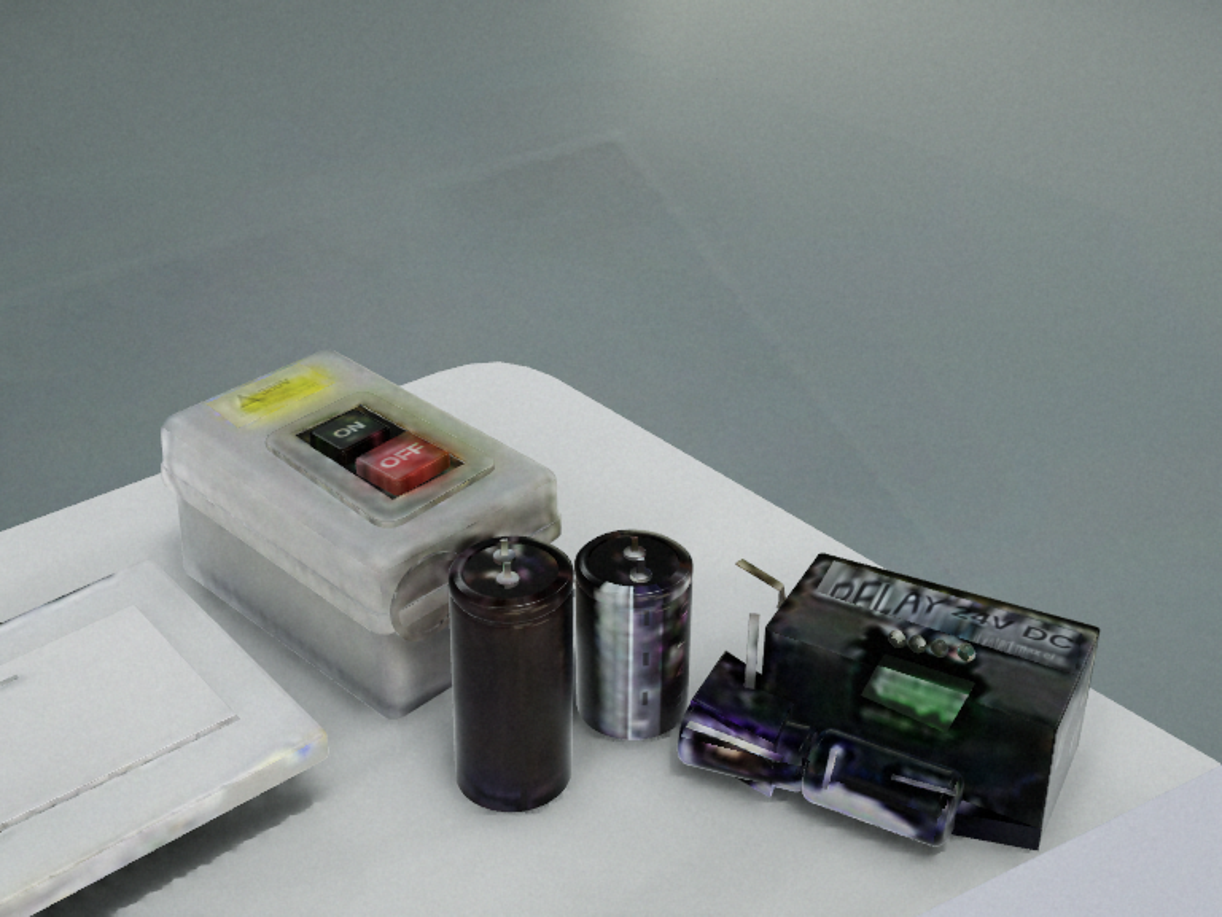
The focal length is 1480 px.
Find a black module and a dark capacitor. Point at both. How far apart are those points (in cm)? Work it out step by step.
Black module: at (992, 694), depth ≈ 32.6 cm
Dark capacitor: at (619, 583), depth ≈ 34.8 cm
Difference across the image ≈ 8.5 cm
Depth difference = 34.8 - 32.6 = 2.2 cm
Total distance = √(difference across the image² + depth difference²) = √(8.5² + 2.2²) = 8.8 cm
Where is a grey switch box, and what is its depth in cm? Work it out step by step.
Position in the image: (293, 532)
Edge pixels: (257, 623), (419, 398)
Size in pixels = √((419 - 257)² + (623 - 398)²) = 277 px
Physical size ≈ 7.5 cm
Depth = focal length × physical size / size in pixels = 1480 × 7.5 / 277 = 40.1 cm
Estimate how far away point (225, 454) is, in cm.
38.8
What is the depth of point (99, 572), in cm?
42.8
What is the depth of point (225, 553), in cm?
40.4
